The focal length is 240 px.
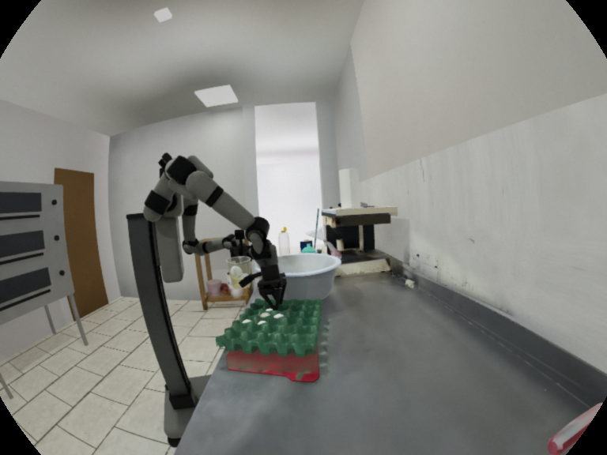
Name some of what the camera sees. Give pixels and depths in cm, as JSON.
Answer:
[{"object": "green egg tray", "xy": [300, 340], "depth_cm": 60.7}, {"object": "white paper towel roll", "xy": [346, 199], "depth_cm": 117.1}]

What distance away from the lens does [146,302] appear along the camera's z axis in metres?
0.873

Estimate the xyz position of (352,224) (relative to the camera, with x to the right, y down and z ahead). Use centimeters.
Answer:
(26.0, -1.5, 126.2)

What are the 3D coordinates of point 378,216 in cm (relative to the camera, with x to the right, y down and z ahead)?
(41.2, -5.8, 126.3)

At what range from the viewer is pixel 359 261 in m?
1.305

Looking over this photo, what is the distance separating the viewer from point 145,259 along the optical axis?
2.856ft

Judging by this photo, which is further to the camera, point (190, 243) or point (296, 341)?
point (190, 243)

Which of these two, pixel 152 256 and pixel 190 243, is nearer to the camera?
pixel 152 256

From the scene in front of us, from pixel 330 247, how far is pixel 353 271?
0.195m

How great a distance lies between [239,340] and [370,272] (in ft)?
3.029

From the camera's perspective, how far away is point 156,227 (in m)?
0.868

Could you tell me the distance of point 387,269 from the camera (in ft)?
4.344

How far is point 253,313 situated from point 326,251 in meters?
0.933

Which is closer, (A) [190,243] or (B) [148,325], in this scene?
(B) [148,325]

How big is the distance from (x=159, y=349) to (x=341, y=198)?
1.182 m

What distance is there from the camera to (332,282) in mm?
1010

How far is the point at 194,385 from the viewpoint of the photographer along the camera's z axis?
112.0 cm

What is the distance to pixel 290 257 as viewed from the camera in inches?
49.12
